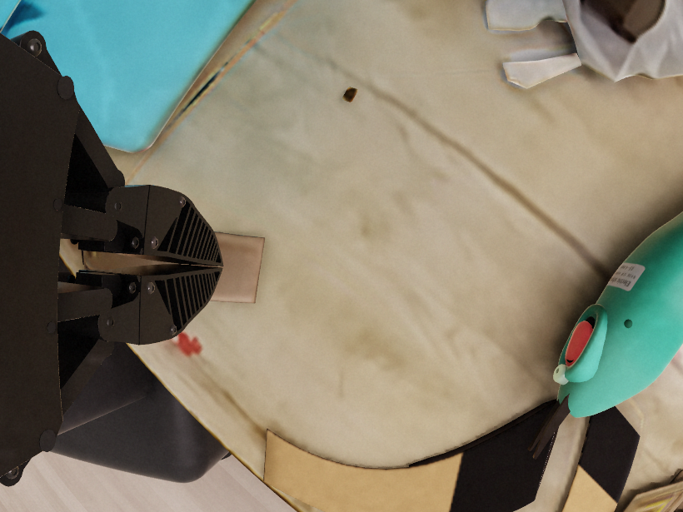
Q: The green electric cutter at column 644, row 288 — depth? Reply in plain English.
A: The estimated depth of the green electric cutter at column 644, row 288 from the camera is 15.6 cm.
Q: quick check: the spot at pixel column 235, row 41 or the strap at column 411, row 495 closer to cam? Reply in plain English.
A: In this photo, of the spot at pixel column 235, row 41 and the strap at column 411, row 495, the one closer to the camera is the strap at column 411, row 495.
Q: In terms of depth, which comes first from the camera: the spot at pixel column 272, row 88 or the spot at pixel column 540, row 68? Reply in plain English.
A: Between the spot at pixel column 272, row 88 and the spot at pixel column 540, row 68, the one that comes first in depth is the spot at pixel column 540, row 68.
